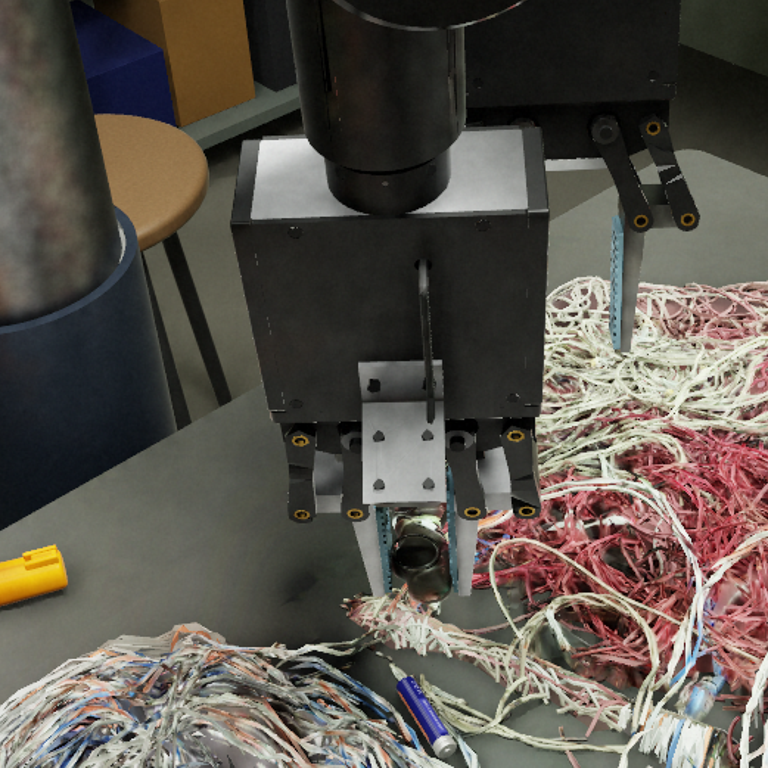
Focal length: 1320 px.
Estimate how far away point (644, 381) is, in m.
0.779
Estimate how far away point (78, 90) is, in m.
0.724
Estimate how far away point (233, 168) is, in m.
2.536
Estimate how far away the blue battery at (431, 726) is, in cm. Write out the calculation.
True size ~ 4.5 cm
Edge pixels: (402, 679), (450, 756)
Apparent size = sqrt((450 - 402)**2 + (756 - 679)**2) = 91 px
Depth = focal length * true size / apparent size = 1320 * 4.5 / 91 = 65.3 cm
